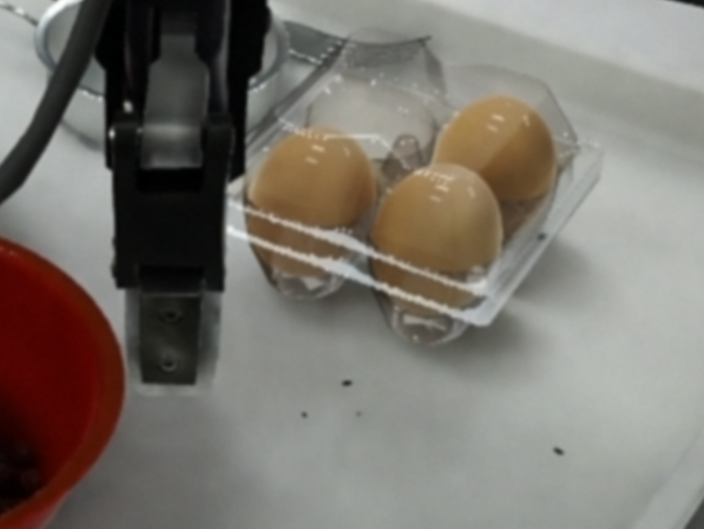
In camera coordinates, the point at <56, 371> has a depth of 691 mm.
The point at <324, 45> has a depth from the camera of 921 mm.
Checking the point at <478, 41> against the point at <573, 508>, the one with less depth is the point at <573, 508>.
